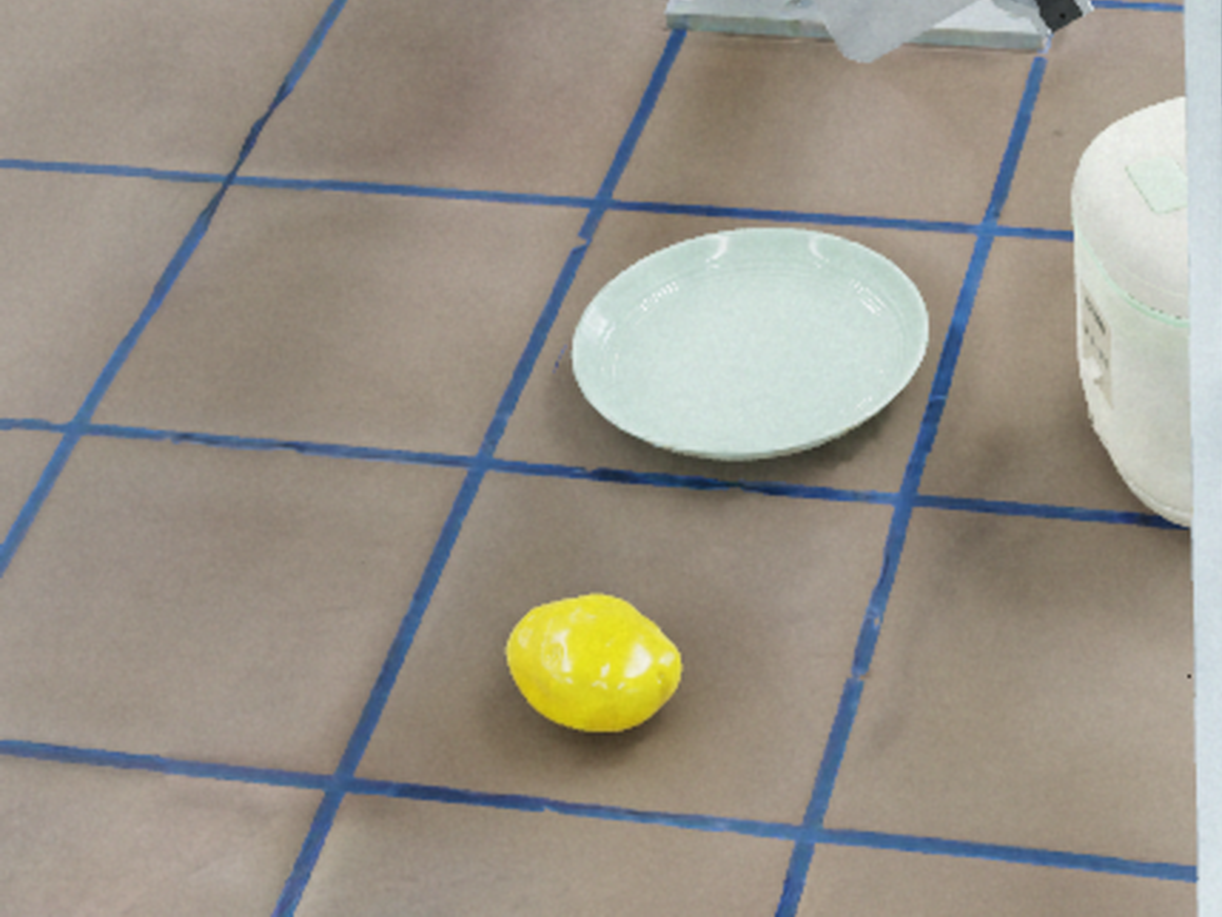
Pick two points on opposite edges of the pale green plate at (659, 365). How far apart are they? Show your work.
Real size ≈ 19.7 cm
Endpoints: (573, 344), (925, 344)
Apparent size = 925 - 573 = 352 px
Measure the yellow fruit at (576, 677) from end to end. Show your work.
Real size ≈ 6.8 cm
Endpoints: (541, 713), (640, 613)
Apparent size = √((640 - 541)² + (713 - 613)²) = 141 px
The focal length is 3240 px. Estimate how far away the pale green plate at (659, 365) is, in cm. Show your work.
Distance = focal length × real size / apparent size = 3240 × 19.7 / 352 = 181.3 cm
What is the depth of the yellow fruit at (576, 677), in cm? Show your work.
Distance = focal length × real size / apparent size = 3240 × 6.8 / 141 = 156.3 cm
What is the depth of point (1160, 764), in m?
1.560
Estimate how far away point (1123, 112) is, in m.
1.996
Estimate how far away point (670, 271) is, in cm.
186.7
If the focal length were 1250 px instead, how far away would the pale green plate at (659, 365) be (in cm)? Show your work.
Distance = focal length × real size / apparent size = 1250 × 19.7 / 352 = 70.0 cm
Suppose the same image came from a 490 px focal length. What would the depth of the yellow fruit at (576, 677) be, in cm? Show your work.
Distance = focal length × real size / apparent size = 490 × 6.8 / 141 = 23.6 cm
